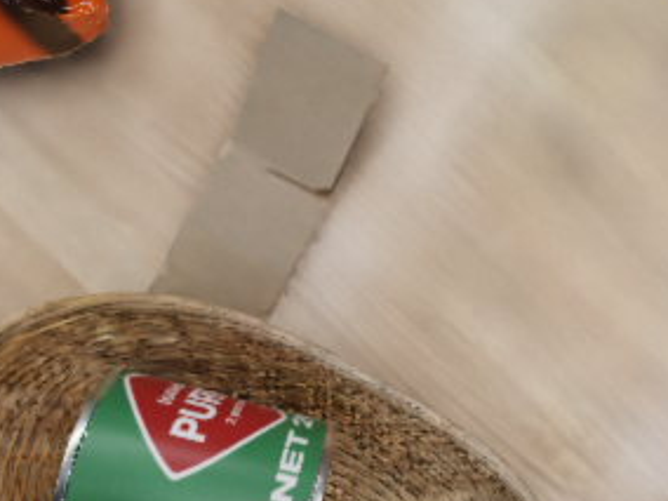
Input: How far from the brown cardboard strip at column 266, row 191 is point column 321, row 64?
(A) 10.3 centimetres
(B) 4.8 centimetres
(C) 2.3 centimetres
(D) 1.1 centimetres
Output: (B)
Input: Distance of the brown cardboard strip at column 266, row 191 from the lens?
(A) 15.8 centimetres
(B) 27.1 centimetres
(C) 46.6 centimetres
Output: (B)
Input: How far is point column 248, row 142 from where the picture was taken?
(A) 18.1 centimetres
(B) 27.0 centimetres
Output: (B)
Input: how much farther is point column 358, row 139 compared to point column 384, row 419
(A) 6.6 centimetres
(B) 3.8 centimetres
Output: (B)
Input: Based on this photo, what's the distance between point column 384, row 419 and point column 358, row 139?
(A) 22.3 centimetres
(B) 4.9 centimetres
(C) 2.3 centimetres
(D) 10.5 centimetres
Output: (D)
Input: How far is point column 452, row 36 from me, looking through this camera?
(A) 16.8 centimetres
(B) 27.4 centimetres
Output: (B)
